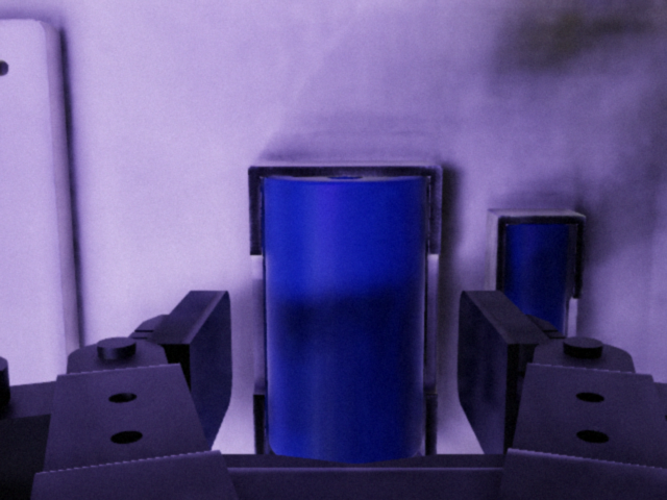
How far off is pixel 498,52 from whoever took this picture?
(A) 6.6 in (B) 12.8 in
(A) 6.6 in
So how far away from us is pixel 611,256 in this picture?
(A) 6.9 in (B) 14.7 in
(A) 6.9 in
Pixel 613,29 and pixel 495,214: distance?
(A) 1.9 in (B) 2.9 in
(A) 1.9 in
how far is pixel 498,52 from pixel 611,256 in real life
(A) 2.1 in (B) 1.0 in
(A) 2.1 in
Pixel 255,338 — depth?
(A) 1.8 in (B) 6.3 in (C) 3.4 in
(B) 6.3 in
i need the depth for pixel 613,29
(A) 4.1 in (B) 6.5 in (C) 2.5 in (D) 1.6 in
(B) 6.5 in
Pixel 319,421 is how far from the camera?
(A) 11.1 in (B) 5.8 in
(B) 5.8 in
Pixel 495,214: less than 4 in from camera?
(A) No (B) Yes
(A) No
